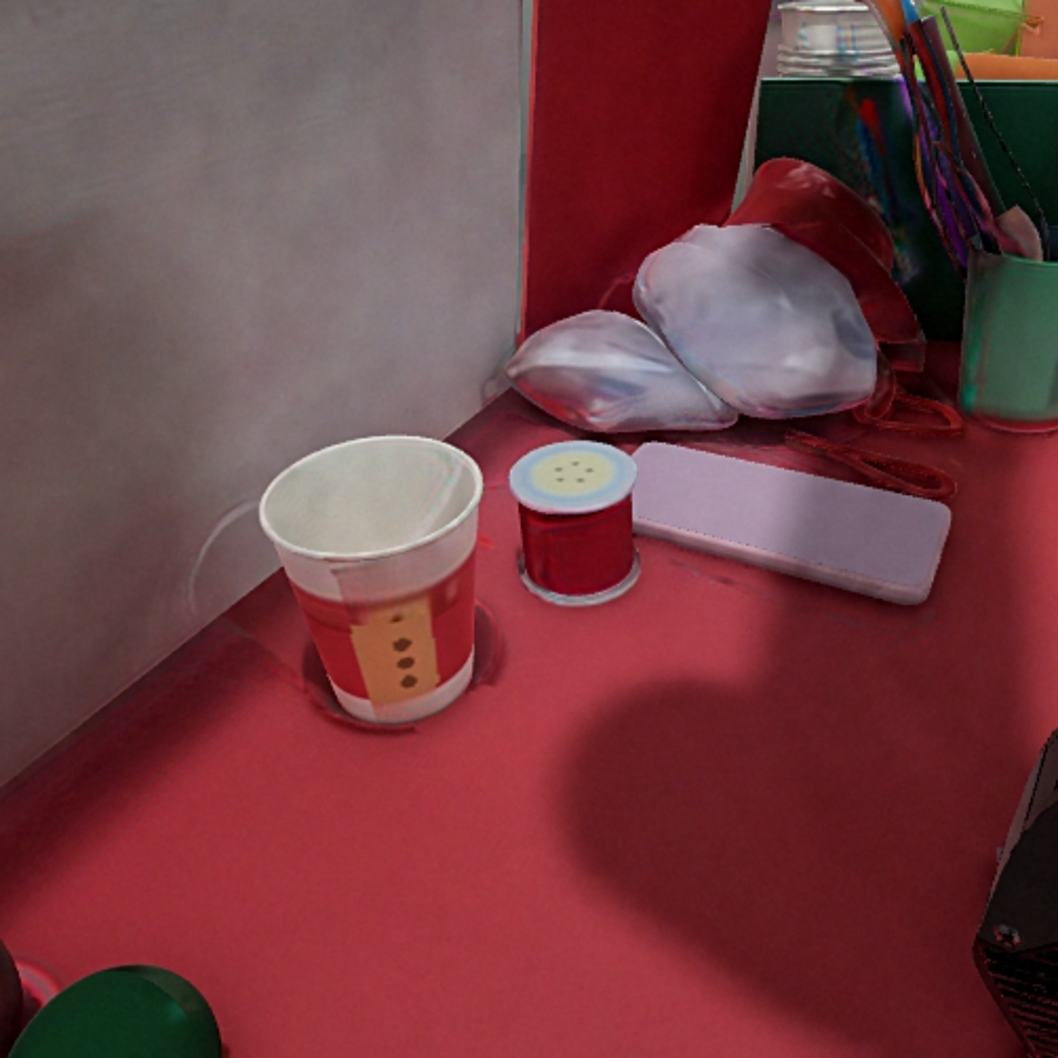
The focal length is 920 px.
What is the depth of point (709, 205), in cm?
55.3
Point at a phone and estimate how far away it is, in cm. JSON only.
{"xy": [865, 559], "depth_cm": 36.9}
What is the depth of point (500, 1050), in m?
0.224
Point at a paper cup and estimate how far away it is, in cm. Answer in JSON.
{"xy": [378, 595], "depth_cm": 27.8}
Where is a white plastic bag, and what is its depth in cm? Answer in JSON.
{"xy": [702, 357], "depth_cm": 45.3}
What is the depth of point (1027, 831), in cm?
15.6
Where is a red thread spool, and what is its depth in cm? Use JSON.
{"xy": [589, 498], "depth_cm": 34.7}
